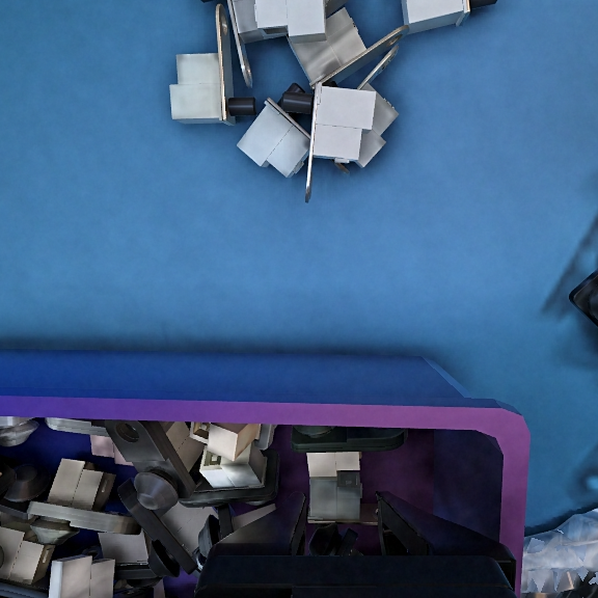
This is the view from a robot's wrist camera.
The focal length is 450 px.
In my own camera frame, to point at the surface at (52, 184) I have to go up.
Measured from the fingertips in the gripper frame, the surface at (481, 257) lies 2.1 inches right, 3.9 inches up and 0.3 inches forward.
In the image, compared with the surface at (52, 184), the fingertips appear lower.
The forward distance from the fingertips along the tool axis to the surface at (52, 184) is 0.7 inches.
